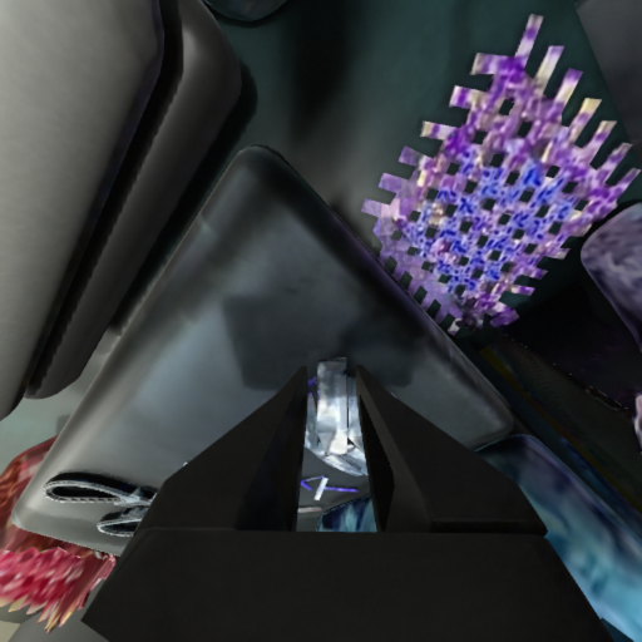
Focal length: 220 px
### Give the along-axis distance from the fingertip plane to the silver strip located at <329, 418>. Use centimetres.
0.9 cm

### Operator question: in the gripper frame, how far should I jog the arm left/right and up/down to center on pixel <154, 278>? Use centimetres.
26.3 cm left, then 2.1 cm down

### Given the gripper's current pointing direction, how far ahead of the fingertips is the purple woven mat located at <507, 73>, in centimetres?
21.9 cm

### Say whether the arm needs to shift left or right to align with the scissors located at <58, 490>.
left

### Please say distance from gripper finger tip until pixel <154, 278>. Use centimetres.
34.7 cm

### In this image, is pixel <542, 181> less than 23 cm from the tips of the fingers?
no

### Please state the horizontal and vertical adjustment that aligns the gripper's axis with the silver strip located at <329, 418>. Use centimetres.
0.0 cm left, then 4.7 cm down

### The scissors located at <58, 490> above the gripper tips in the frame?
no

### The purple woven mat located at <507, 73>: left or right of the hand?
right

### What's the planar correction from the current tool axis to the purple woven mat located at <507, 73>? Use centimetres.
17.2 cm right, then 19.2 cm up

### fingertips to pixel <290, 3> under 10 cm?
no

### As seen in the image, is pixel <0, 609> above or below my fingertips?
below

